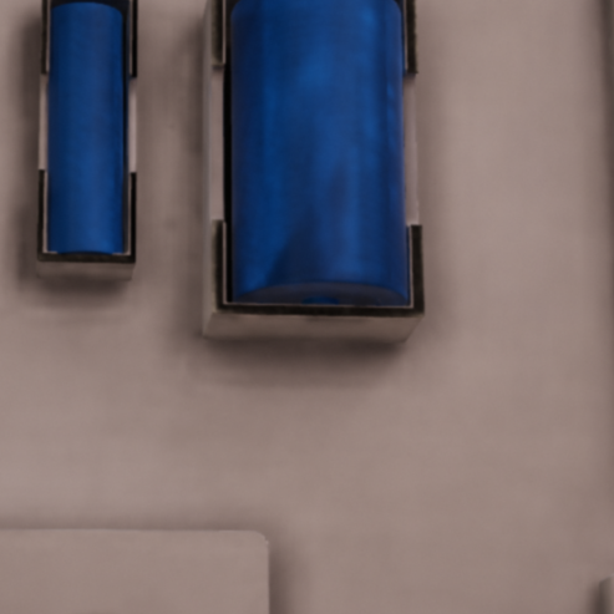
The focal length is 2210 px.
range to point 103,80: 41.7 cm
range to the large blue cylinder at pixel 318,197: 39.7 cm
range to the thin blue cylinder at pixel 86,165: 41.2 cm
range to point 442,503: 41.9 cm
